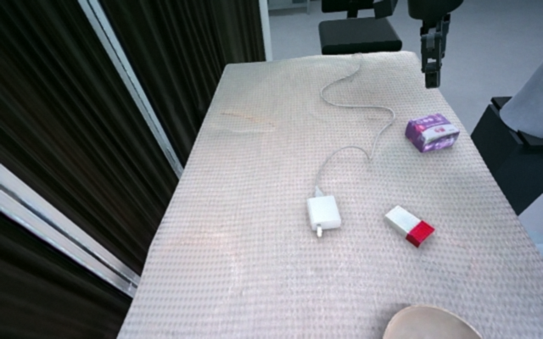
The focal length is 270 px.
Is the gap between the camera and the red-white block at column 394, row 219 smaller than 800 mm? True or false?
true

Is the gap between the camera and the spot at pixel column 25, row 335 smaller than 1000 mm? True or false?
true

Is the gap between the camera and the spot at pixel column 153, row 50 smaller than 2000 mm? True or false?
true

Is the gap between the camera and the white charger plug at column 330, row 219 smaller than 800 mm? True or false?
true

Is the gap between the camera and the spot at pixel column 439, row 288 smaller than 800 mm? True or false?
true

